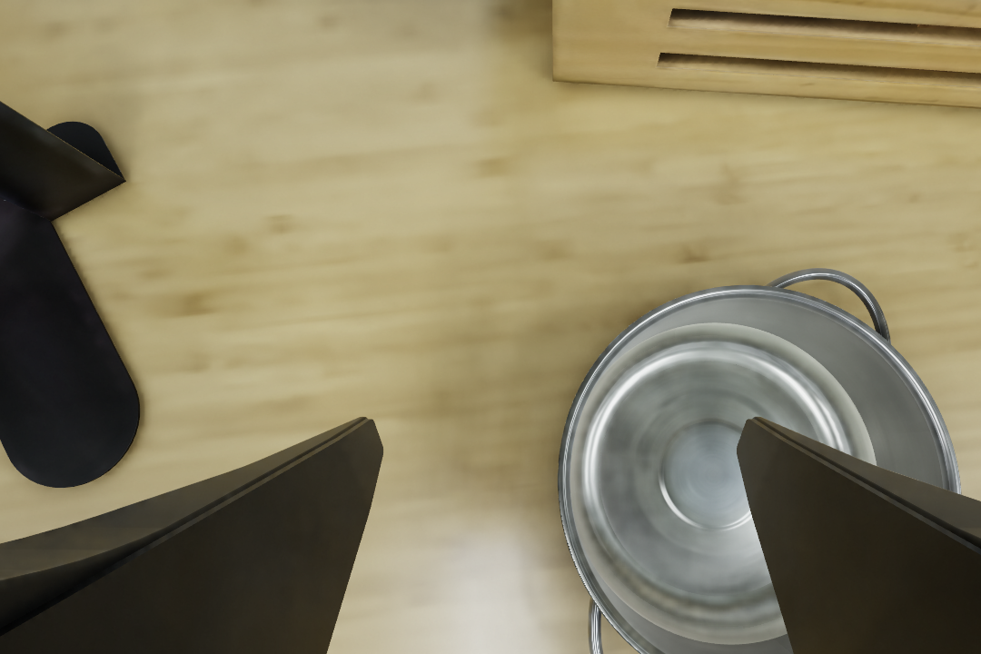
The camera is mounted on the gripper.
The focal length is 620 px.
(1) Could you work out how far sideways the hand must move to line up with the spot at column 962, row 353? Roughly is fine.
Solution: 6 inches right
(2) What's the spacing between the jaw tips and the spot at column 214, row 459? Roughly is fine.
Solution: 7 inches
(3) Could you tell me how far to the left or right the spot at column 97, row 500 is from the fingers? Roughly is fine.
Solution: 7 inches left
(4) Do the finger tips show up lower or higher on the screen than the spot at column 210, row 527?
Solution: higher
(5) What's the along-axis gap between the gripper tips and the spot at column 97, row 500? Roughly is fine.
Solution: 2 inches
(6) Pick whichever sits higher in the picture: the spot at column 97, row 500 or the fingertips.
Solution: the fingertips
